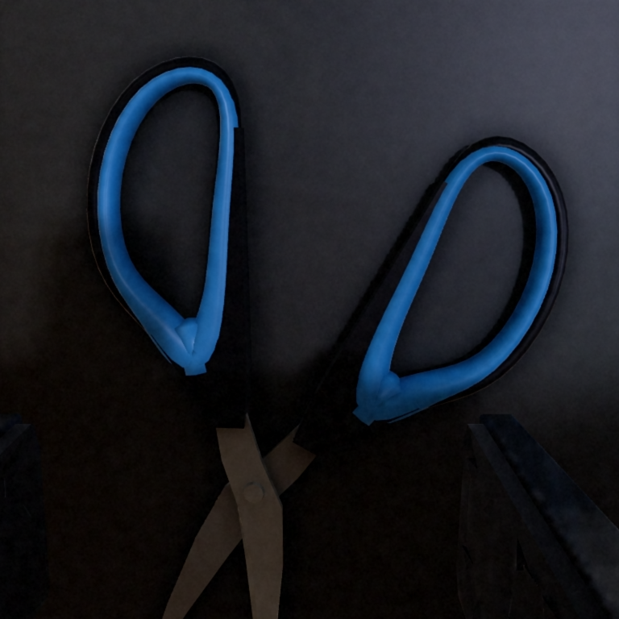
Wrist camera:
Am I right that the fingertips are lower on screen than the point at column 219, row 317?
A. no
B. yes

B. yes

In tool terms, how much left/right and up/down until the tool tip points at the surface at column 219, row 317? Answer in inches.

left by 0.5 inches, up by 0.3 inches

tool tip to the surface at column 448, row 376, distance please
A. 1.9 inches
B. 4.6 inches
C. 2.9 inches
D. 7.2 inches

C. 2.9 inches

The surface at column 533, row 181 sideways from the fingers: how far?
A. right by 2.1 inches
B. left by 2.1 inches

A. right by 2.1 inches

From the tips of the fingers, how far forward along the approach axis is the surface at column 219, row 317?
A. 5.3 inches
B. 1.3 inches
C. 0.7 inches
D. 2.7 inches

D. 2.7 inches

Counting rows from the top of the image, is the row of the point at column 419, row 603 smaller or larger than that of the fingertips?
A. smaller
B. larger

B. larger

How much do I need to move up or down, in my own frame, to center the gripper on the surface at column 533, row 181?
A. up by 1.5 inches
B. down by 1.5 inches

A. up by 1.5 inches

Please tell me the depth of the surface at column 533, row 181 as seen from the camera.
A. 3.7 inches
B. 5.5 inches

B. 5.5 inches

